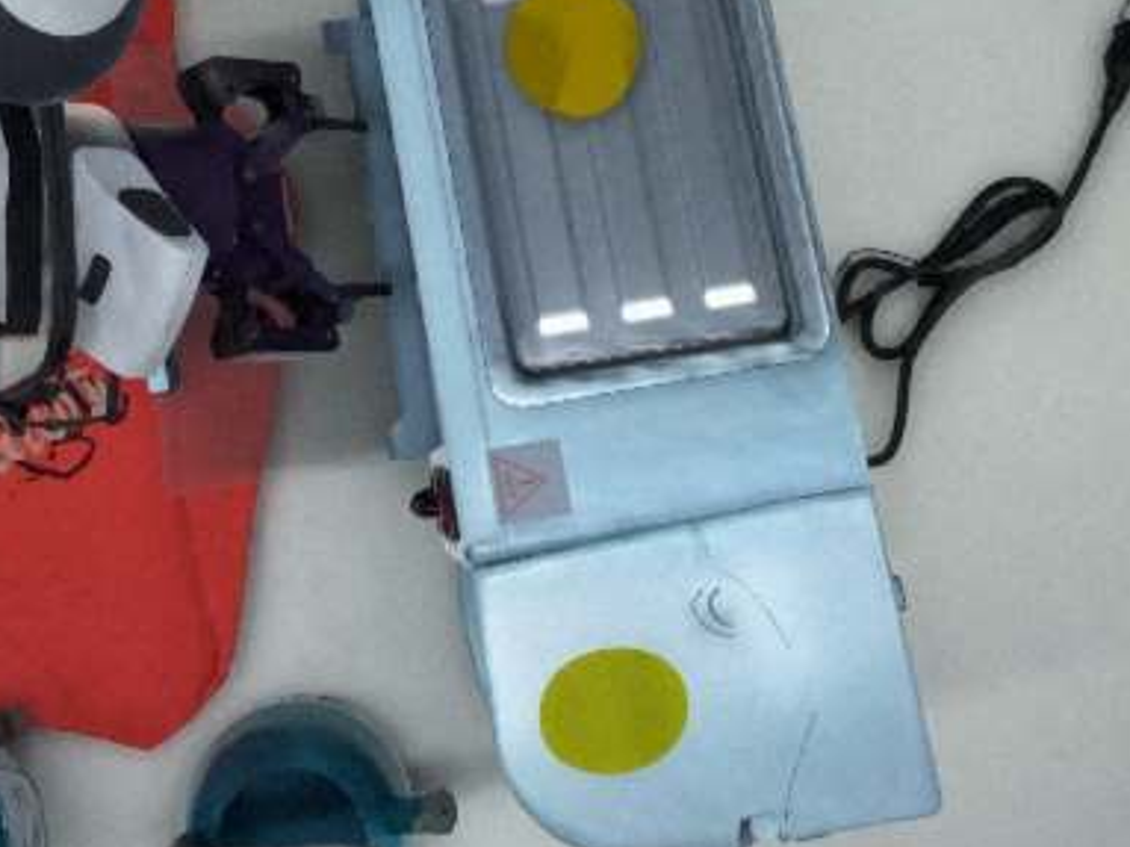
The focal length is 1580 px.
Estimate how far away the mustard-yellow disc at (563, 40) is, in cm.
71.6
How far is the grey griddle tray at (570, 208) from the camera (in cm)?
71.7
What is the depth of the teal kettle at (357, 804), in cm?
81.9
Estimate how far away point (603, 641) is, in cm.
66.8
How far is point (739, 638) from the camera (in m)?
0.668
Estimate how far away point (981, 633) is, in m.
0.876
